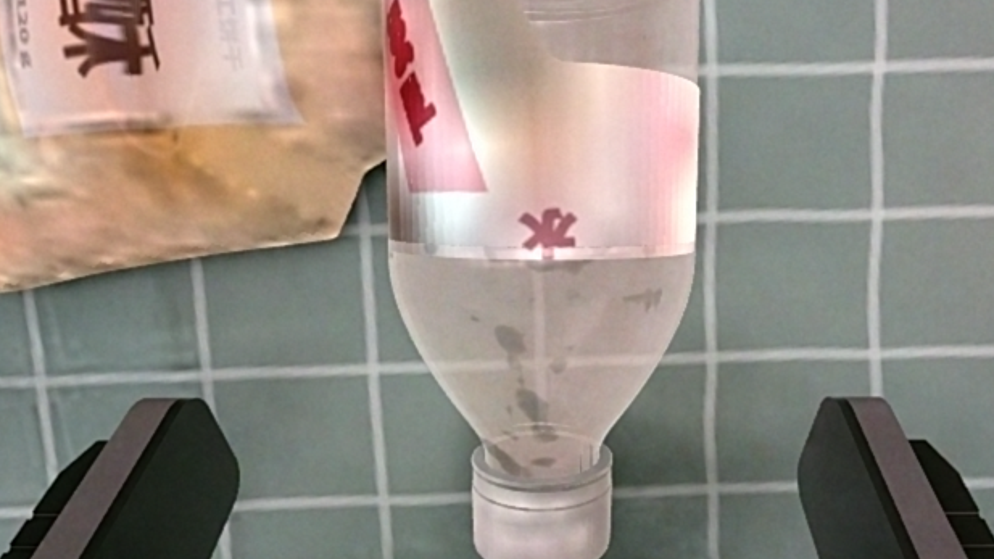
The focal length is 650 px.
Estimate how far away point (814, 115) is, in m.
0.171
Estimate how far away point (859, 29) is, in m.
0.169
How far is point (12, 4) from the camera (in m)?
0.141
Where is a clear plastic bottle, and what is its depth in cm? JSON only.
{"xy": [537, 15], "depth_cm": 10.6}
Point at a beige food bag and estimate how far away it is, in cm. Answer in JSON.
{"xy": [152, 57], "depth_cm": 14.6}
